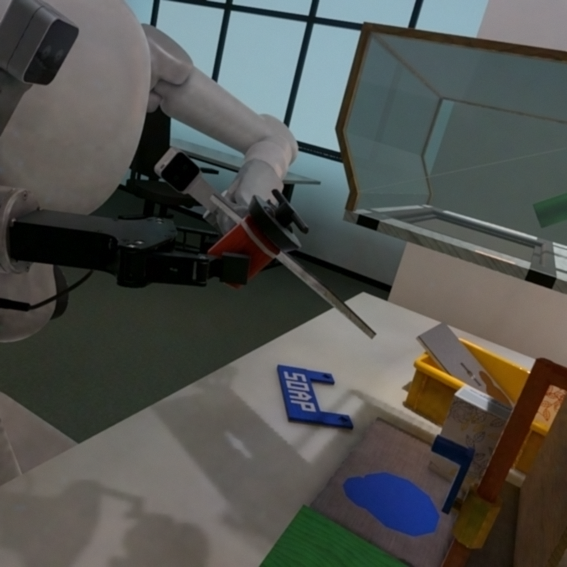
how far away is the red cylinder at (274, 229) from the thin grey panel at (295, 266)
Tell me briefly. About 0.088 metres, straight-line.
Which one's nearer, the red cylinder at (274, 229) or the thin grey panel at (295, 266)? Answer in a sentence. I'd say the red cylinder.
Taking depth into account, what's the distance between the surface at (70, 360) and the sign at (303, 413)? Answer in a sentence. They're about 1.605 metres apart.
